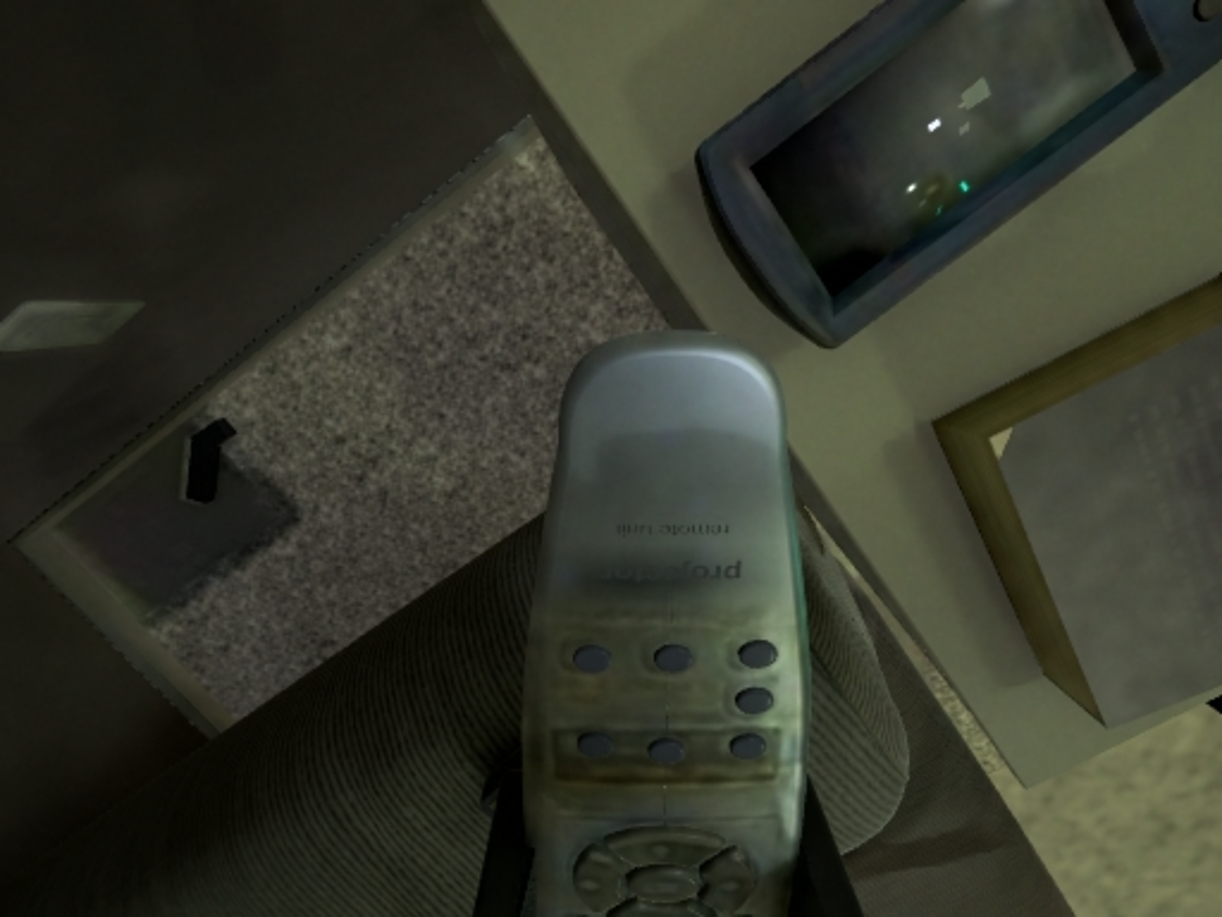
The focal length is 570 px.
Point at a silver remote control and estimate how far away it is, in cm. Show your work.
Pixel: (612, 724)
Edge pixels: (529, 623), (806, 623)
Span in pixels = 806 - 529 = 277 px
Physical span ≈ 3.9 cm
Distance = focal length · physical span / span in pixels = 570 · 3.9 / 277 = 8.0 cm
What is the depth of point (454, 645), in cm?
32.6
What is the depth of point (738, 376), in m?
0.071
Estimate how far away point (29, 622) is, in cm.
95.0
